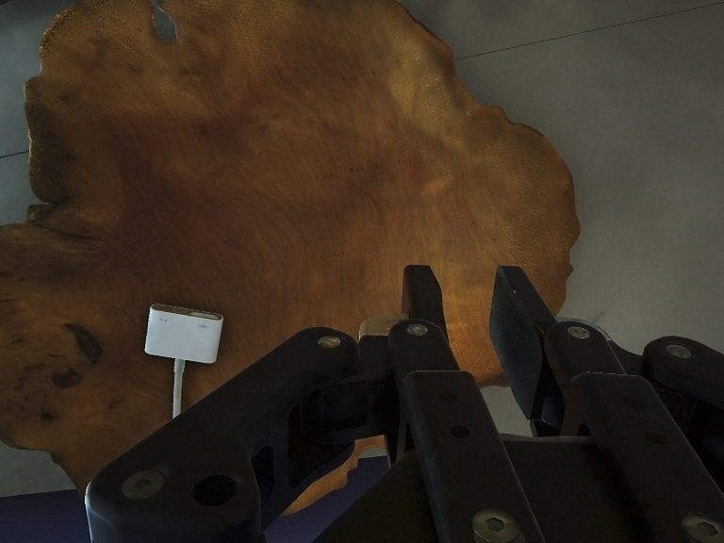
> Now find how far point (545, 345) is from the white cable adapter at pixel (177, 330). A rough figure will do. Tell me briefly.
Around 23 cm, point to point.
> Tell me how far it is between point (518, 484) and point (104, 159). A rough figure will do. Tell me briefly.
Around 24 cm, point to point.
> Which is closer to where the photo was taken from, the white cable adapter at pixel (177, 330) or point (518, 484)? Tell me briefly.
Point (518, 484).
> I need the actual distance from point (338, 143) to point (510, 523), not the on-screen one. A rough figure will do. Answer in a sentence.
That's roughly 21 cm.
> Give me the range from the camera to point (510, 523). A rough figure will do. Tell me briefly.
Depth: 7 cm.
